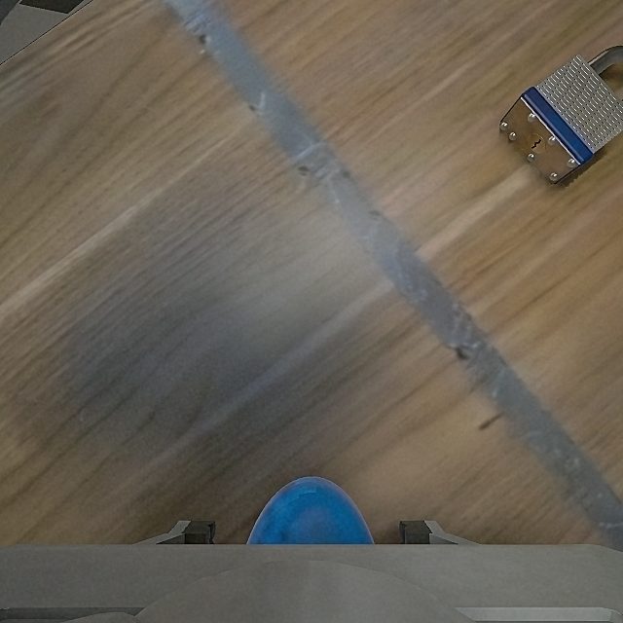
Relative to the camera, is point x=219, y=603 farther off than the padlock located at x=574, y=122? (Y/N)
N
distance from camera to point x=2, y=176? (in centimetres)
22.8 cm, roughly.
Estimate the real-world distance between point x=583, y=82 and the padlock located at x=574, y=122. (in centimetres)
Looks like 2.0 cm.
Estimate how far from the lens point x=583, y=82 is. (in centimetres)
20.8 cm.
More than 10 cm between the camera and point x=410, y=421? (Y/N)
Y
